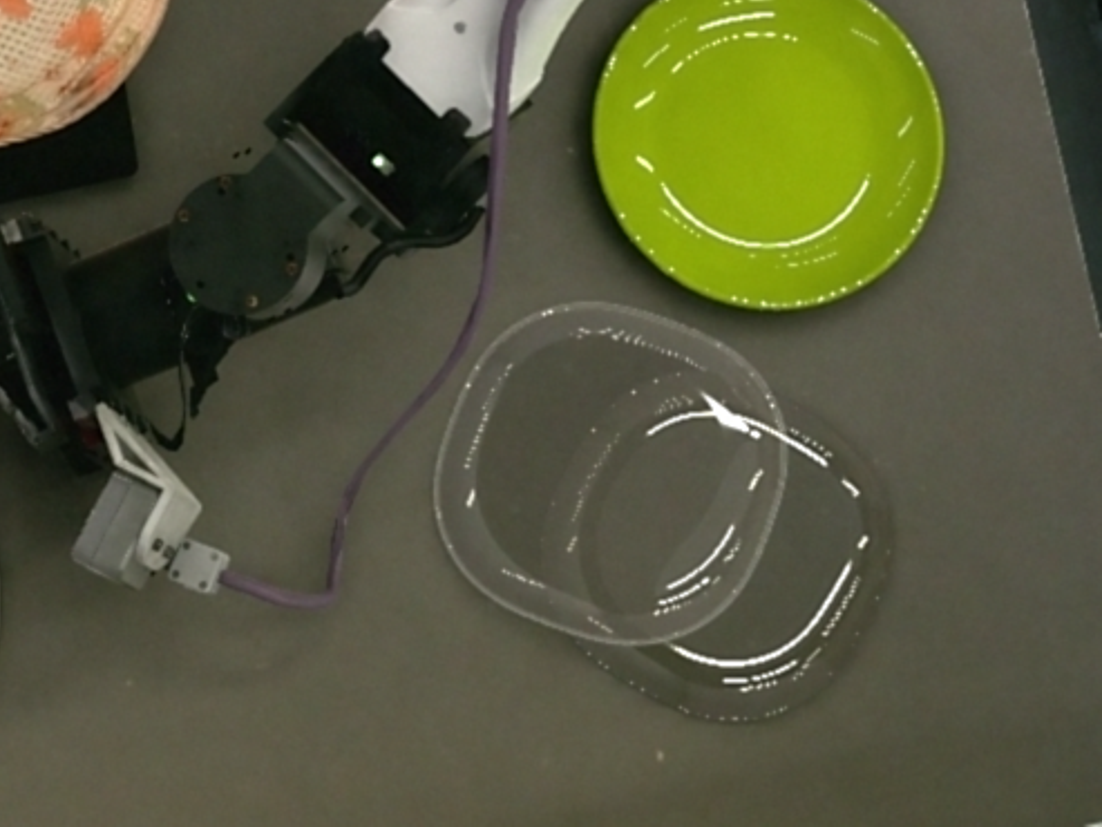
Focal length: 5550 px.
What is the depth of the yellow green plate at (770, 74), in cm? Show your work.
Actual size ~ 15.3 cm
Edges: (592, 137), (943, 137)
Apparent size = 943 - 592 = 351 px
Depth = focal length * actual size / apparent size = 5550 * 15.3 / 351 = 241.9 cm
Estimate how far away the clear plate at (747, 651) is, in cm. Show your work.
Actual size ~ 14.0 cm
Edges: (661, 703), (864, 455)
Apparent size = sqrt((864 - 661)**2 + (703 - 455)**2) = 320 px
Depth = focal length * actual size / apparent size = 5550 * 14.0 / 320 = 242.8 cm
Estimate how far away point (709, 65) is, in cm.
241.8
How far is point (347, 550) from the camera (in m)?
2.361
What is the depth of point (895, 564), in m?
2.376
